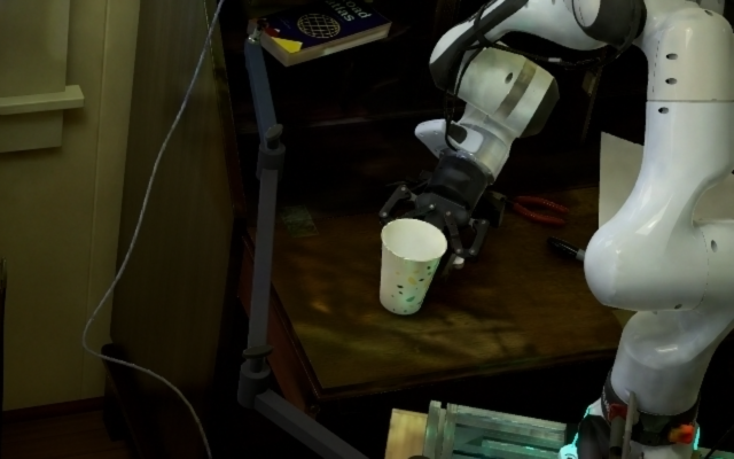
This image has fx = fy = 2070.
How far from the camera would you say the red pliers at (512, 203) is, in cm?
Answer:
306cm
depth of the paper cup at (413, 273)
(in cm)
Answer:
278cm
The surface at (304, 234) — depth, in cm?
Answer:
294cm
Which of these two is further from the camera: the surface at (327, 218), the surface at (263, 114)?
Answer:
the surface at (327, 218)
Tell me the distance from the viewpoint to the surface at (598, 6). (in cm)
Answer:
246cm
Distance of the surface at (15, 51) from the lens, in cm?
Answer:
323cm
